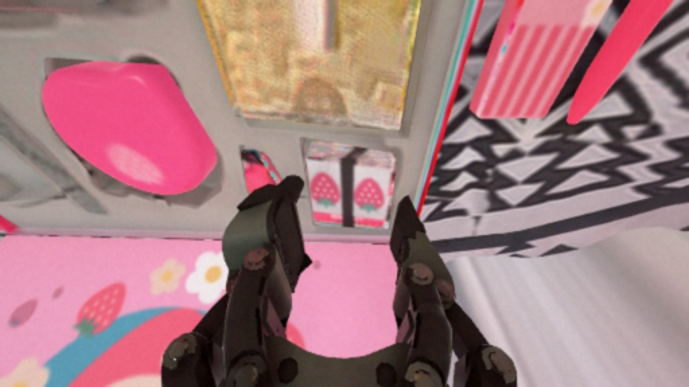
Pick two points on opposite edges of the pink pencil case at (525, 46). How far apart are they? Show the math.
Physical span: about 4.9 cm
Opposite edges: (495, 29), (570, 73)
Span in pixels = sqrt((570 - 495)^2 + (73 - 29)^2) = 87 px
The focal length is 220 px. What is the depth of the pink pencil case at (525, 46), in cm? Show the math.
Depth = focal length * physical span / span in pixels = 220 * 4.9 / 87 = 12.4 cm
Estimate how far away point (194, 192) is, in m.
0.16
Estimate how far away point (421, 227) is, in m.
0.11
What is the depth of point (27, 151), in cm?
13.2
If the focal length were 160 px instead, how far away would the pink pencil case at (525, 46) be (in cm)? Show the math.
Depth = focal length * physical span / span in pixels = 160 * 4.9 / 87 = 9.0 cm
